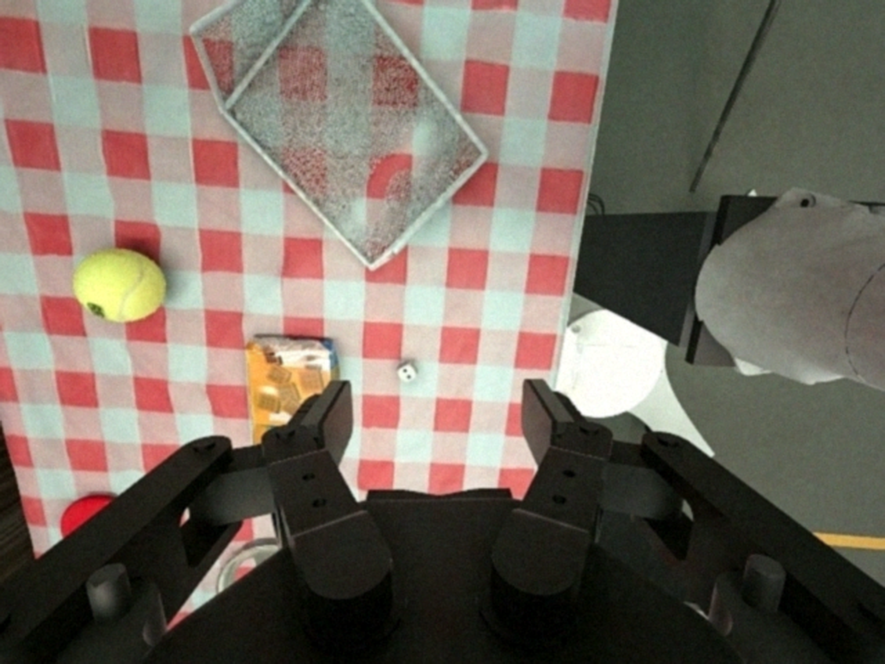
The lateral offset of the point at (250, 96) from the gripper fingertips is 164 mm left.
I can touch the wire mesh holder @ (233, 6) with my fingertips by moving 139 mm left, 211 mm up and 187 mm forward.
From the end effector fingertips to the point at (465, 422) it is 309 mm.
To center on the yellow tennis ball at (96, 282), the arm must translate left.
